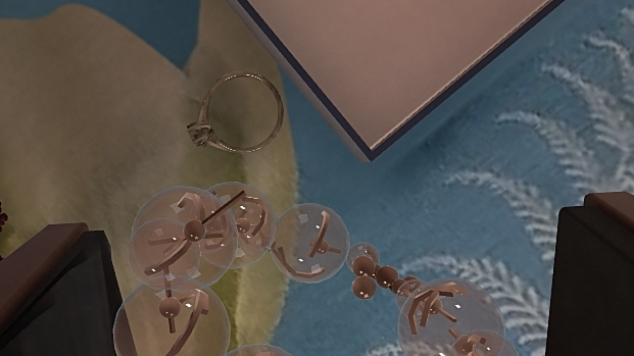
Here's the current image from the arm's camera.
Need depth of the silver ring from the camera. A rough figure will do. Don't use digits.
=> seven inches
